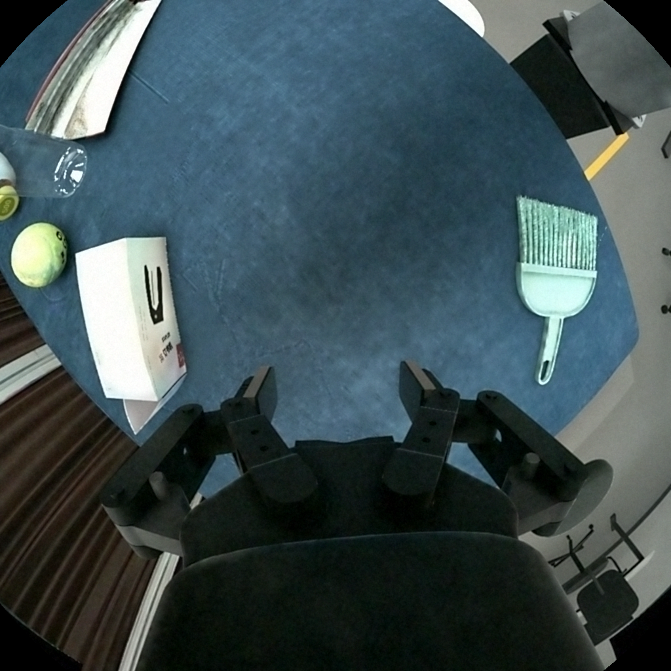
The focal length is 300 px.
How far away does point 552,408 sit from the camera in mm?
295

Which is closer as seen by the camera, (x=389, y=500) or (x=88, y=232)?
(x=389, y=500)

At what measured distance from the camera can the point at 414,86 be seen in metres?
0.188

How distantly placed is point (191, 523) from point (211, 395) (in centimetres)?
23.3

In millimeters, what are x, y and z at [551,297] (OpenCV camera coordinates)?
(221, -39, 246)

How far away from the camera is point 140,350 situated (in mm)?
190

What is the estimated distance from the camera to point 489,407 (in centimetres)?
9.7

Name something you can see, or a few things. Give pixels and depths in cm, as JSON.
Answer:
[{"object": "yellow green tennis ball", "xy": [44, 255], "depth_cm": 17.3}, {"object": "clear plastic bottle", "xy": [46, 176], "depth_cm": 14.2}, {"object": "light green dustpan brush", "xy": [552, 286], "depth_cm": 24.2}, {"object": "white cardboard box", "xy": [134, 294], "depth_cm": 18.1}, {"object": "paper fan", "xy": [86, 112], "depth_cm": 15.9}]

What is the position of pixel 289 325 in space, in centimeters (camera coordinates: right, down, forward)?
(-4.0, -0.8, 25.1)

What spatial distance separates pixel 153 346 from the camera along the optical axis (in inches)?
8.15

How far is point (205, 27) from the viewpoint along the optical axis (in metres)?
0.155

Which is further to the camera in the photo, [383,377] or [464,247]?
[383,377]

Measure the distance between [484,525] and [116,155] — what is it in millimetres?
355

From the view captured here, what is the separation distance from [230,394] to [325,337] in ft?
0.353

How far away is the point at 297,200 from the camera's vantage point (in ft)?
0.720

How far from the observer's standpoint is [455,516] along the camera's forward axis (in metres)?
0.055

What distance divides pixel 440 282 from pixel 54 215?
414 millimetres

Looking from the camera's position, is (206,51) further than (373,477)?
Yes
